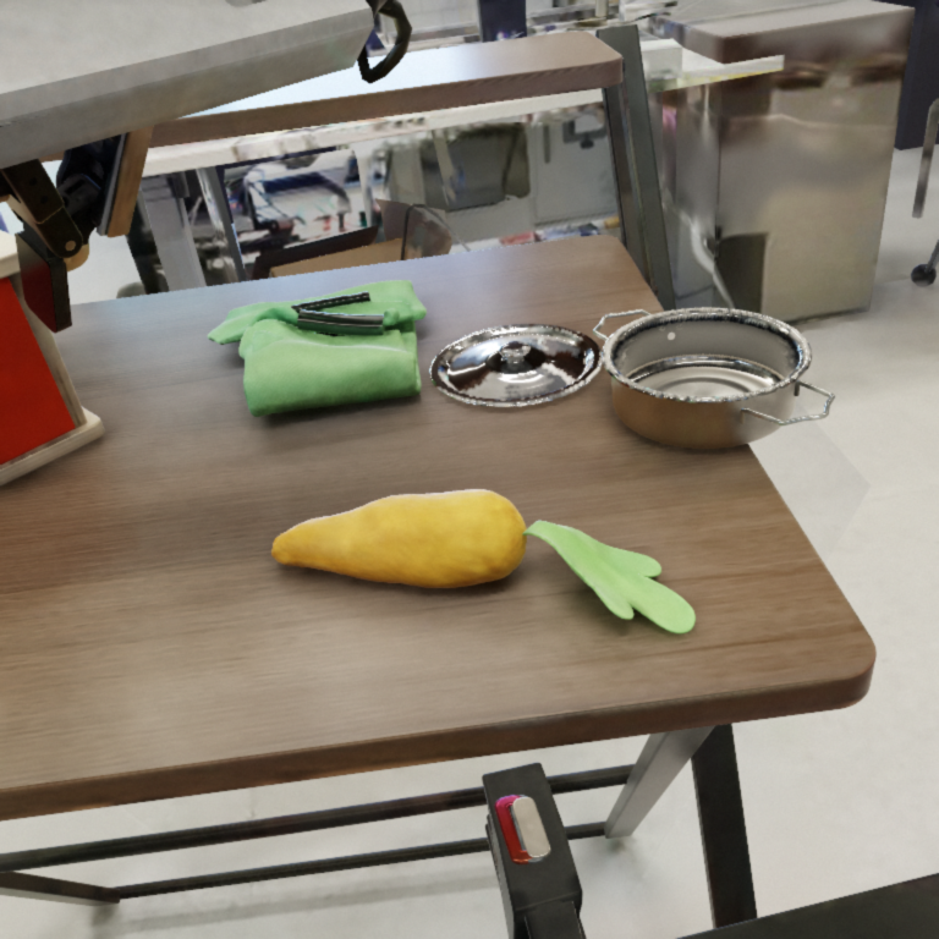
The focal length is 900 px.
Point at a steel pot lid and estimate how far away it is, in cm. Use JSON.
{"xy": [466, 377], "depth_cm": 50.7}
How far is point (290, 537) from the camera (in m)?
0.375
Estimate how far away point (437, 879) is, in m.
1.022
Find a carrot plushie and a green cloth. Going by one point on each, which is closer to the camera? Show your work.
Carrot plushie: pixel (406, 528), depth ≈ 34.9 cm
Green cloth: pixel (283, 367), depth ≈ 47.3 cm
Compare the depths: 34.9 < 47.3
Closer to the camera: carrot plushie
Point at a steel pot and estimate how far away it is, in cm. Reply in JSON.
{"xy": [680, 361], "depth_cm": 49.2}
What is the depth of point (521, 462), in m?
0.433
